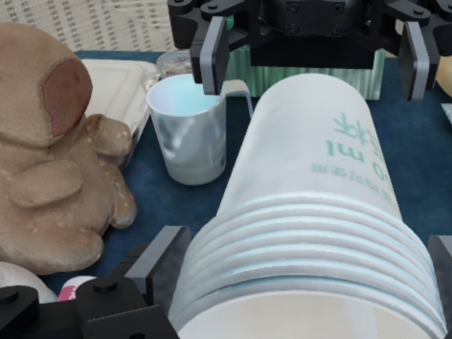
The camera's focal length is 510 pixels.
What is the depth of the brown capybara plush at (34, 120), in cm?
39.8
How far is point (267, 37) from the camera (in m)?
0.284
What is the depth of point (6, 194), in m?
0.399
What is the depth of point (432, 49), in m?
0.234
